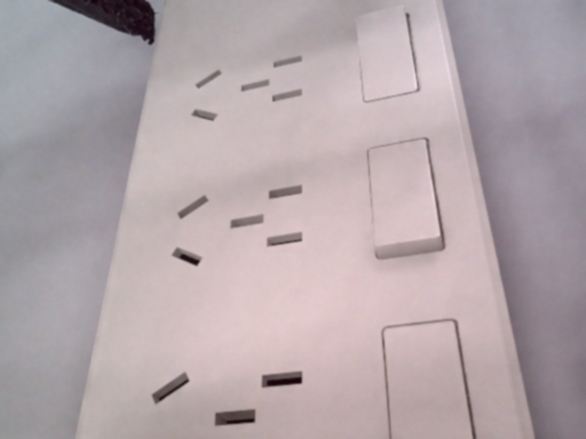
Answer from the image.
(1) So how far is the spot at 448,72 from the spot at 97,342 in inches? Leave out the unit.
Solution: 4.0
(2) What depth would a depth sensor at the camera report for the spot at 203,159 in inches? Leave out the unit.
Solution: 5.9
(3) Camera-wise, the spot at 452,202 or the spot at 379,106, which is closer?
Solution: spot at 452,202
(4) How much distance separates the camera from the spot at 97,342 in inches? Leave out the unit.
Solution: 5.0
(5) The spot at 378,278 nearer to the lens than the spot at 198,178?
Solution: Yep.
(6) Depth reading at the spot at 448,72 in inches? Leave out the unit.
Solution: 5.5
